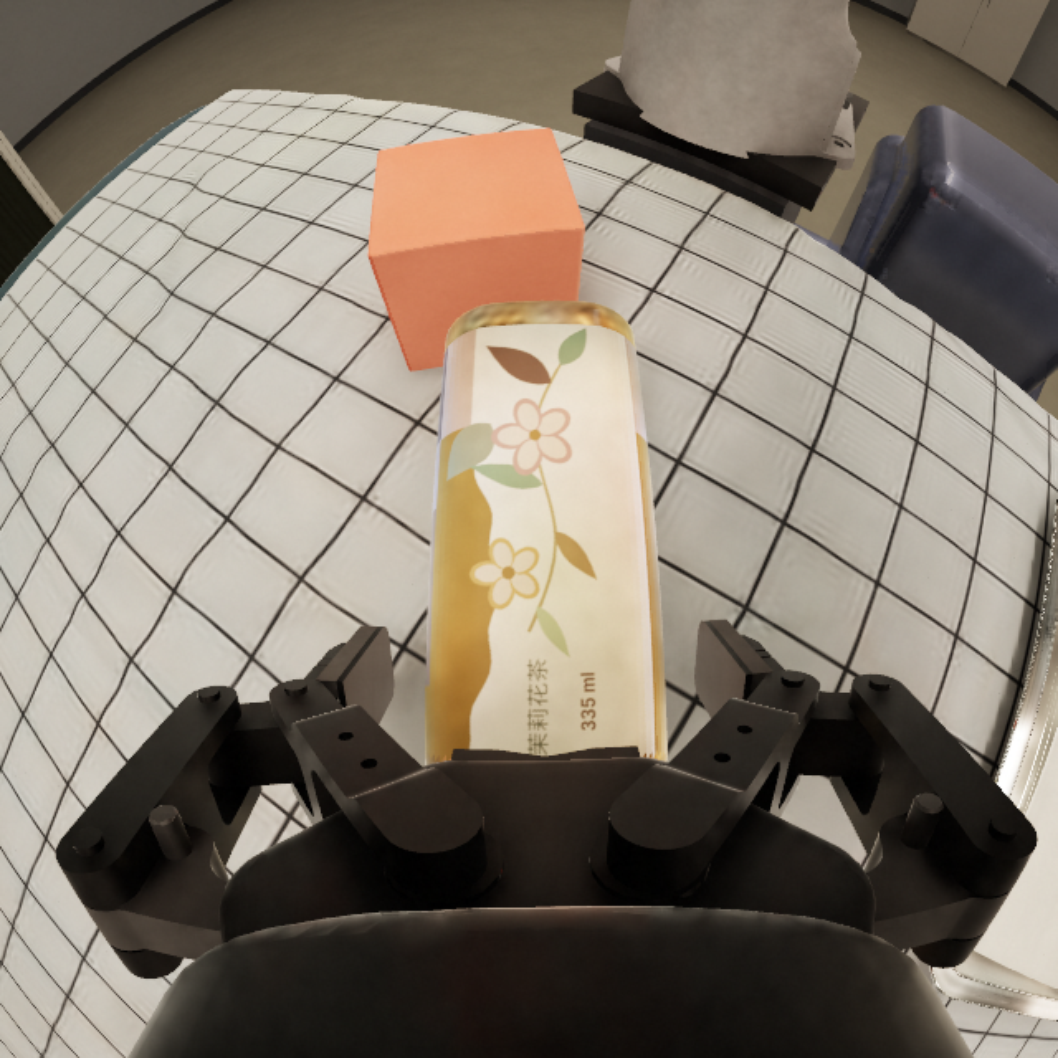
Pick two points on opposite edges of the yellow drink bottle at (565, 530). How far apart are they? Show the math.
True size ≈ 5.7 cm
Edge pixels: (431, 533), (656, 529)
Size in pixels = √((656 - 431)² + (533 - 529)²) = 225 px
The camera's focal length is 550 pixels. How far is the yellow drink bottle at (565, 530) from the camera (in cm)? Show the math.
Distance from the camera = focal length × true size / size in pixels = 550 × 5.7 / 225 = 13.9 cm
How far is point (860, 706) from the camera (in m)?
0.09
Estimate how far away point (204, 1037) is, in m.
0.02
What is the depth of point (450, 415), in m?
0.15
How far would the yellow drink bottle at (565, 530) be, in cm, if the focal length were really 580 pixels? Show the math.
Distance from the camera = focal length × true size / size in pixels = 580 × 5.7 / 225 = 14.7 cm
